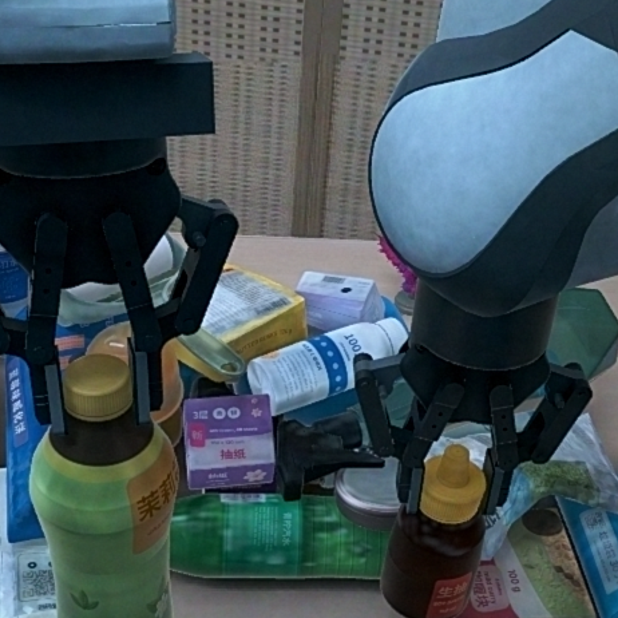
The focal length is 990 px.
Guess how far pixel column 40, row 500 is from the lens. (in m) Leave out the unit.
0.466

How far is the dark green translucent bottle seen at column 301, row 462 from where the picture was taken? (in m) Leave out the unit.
0.714

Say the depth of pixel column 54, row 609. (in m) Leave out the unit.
0.658

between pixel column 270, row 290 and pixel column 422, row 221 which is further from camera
pixel column 270, row 290

